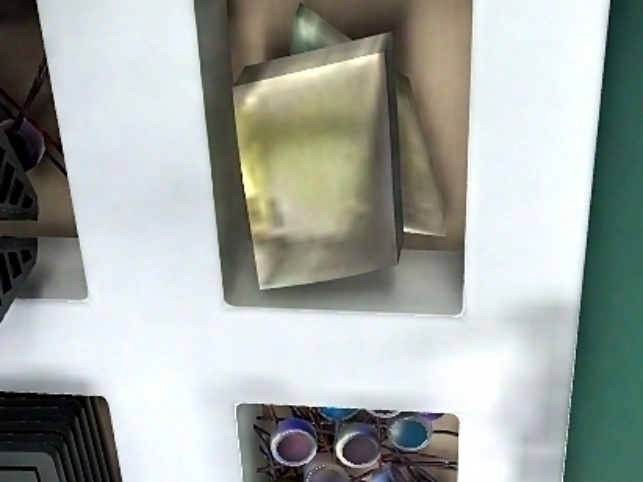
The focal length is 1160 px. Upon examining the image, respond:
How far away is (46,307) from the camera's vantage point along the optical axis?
21.0cm

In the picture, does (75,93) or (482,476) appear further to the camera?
(482,476)

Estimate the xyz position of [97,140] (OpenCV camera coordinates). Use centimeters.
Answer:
(-3.6, -1.6, 19.0)

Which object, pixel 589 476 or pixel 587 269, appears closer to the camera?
pixel 587 269

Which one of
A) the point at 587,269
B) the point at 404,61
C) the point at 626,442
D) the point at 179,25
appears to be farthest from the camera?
the point at 626,442

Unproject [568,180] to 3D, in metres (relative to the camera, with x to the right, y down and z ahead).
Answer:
(0.039, -0.010, 0.184)

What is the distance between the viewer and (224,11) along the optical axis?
19.7 cm

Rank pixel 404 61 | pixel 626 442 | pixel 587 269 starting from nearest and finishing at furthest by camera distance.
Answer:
1. pixel 404 61
2. pixel 587 269
3. pixel 626 442

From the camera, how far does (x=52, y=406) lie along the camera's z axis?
0.777 feet

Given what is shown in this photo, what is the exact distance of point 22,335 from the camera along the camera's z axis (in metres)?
0.214

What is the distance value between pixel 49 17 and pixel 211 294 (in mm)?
55

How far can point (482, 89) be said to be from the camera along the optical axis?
0.582 ft

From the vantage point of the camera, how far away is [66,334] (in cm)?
21.3

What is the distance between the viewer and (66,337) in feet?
0.699

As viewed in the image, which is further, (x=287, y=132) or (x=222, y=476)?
(x=222, y=476)

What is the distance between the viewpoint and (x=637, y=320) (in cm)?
22.6

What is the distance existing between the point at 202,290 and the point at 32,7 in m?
0.057

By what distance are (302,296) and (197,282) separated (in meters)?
0.019

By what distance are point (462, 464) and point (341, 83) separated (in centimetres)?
7.9

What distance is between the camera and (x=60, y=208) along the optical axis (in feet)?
0.739

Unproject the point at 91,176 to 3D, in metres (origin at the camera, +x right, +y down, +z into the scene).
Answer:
(-0.038, -0.011, 0.194)

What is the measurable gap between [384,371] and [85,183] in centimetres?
6.2

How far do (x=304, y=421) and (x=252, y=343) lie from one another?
0.113 ft
